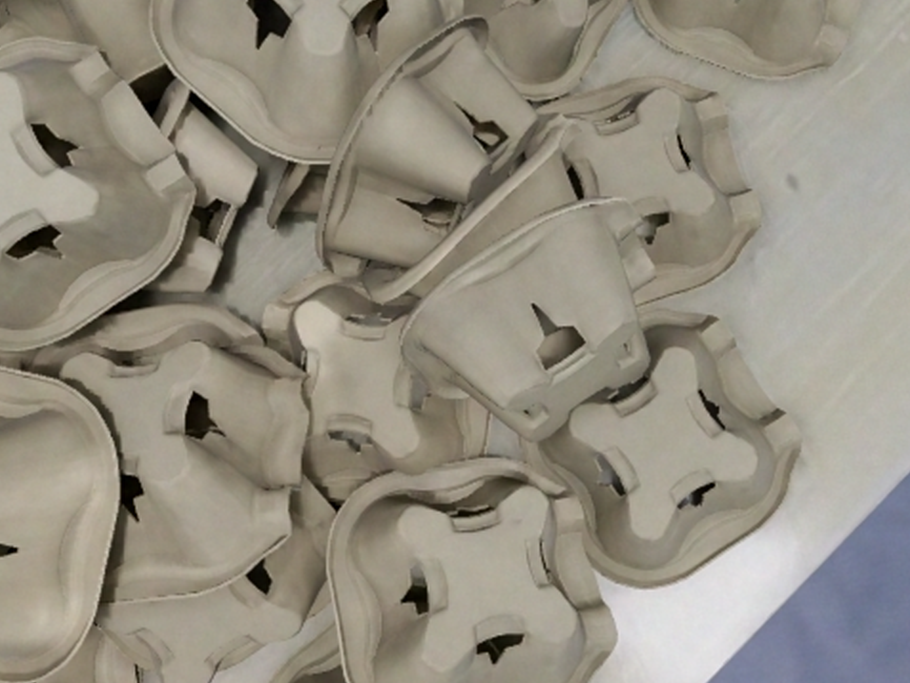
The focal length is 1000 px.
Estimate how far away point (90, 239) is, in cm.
36.9
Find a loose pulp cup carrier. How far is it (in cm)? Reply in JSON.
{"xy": [567, 634], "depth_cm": 37.3}
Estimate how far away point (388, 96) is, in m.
0.368
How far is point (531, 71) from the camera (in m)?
0.466
